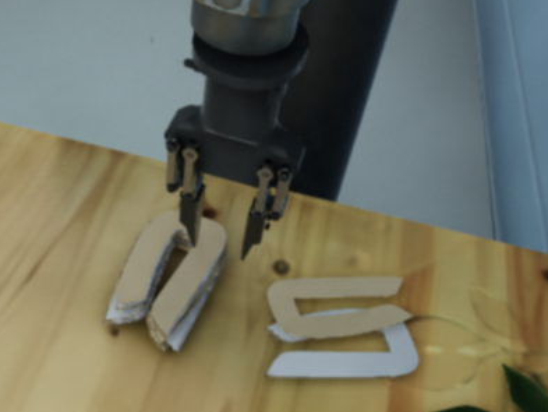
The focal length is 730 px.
Please tell me the depth of point (20, 98) as seen from the camera. Give it in cm. A rough figure will do.

roughly 187 centimetres

depth from camera for point (289, 239)
Give it in cm. A rough figure will do.

roughly 67 centimetres

How far is point (311, 347) located from point (289, 239) in cm? A rough figure will do.

roughly 12 centimetres

